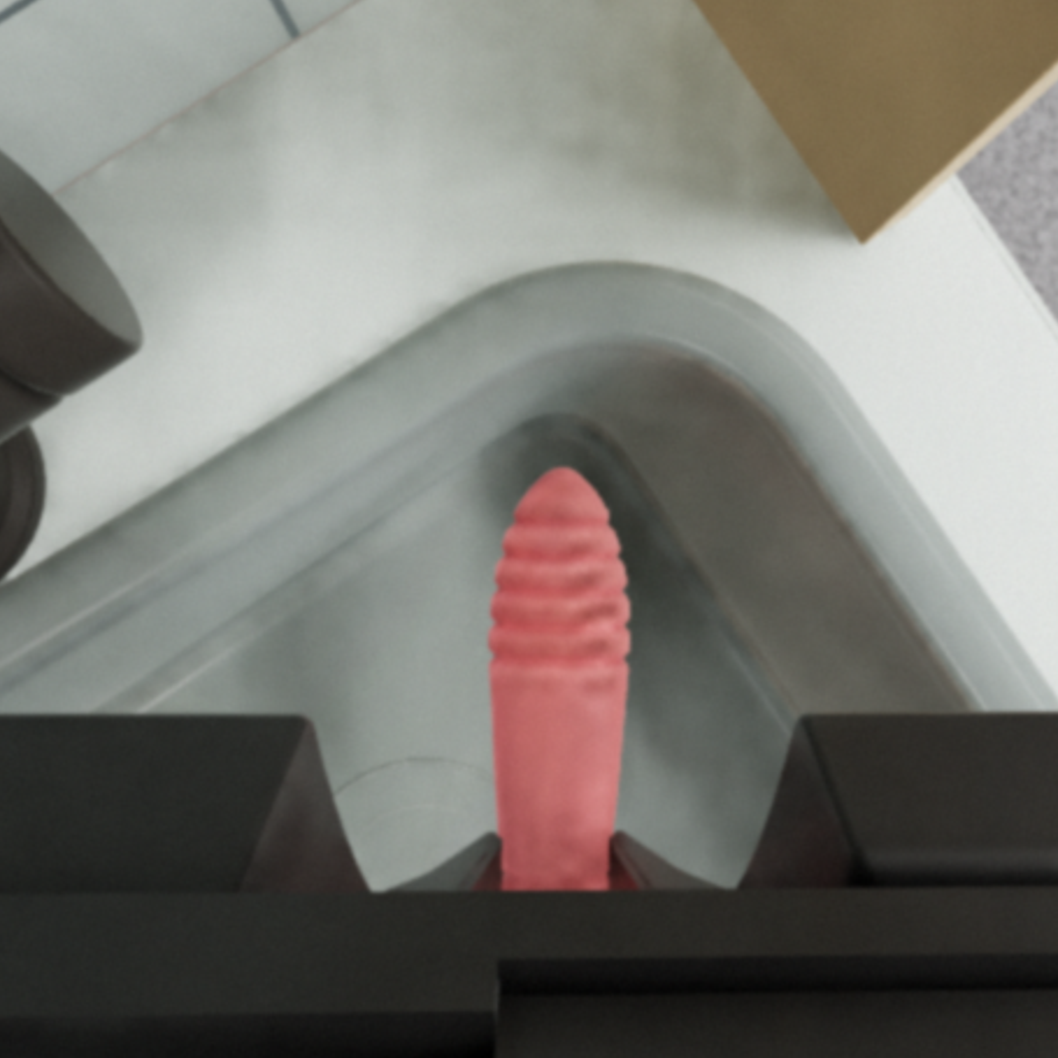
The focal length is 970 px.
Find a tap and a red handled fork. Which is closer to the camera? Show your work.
Tap: pixel (15, 289), depth: about 9.8 cm
Red handled fork: pixel (573, 756), depth: about 14.6 cm
Compare the depths: 9.8 < 14.6
Closer to the camera: tap
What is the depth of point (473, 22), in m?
0.151
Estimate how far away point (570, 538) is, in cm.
15.0
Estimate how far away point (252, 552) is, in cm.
15.5
